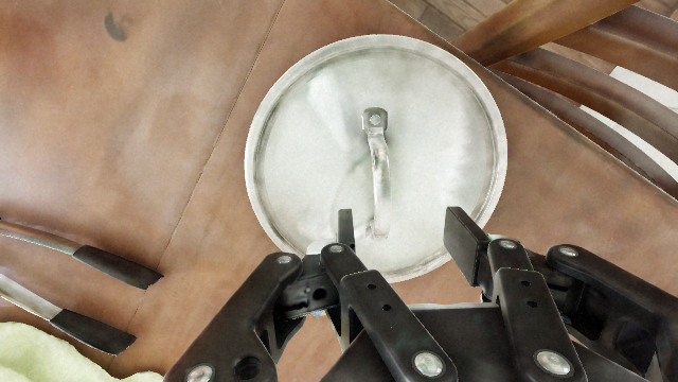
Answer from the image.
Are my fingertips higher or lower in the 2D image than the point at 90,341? Higher.
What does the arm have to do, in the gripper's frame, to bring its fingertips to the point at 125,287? Left 9.2 inches, down 5.0 inches, forward 4.8 inches.
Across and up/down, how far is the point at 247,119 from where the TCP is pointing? Left 4.0 inches, up 1.3 inches.
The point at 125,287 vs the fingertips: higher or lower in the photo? Lower.
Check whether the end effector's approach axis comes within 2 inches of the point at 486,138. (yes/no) No.
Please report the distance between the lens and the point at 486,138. 9.3 inches.
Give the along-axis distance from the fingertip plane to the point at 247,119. 4.8 inches.
